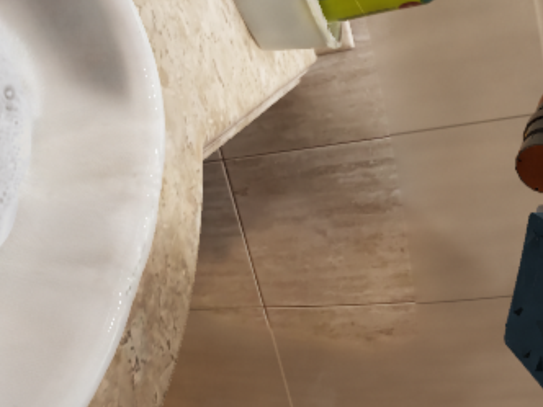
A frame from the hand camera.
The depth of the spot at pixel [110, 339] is 0.31 meters.
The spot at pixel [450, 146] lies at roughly 0.86 meters from the camera.
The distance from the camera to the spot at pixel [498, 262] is 0.91 meters.
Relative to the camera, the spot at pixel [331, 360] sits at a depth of 1.12 meters.
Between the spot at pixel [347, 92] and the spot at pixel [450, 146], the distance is 0.19 meters.
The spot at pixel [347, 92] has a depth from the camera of 0.88 meters.
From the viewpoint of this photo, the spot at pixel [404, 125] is 0.87 meters away.
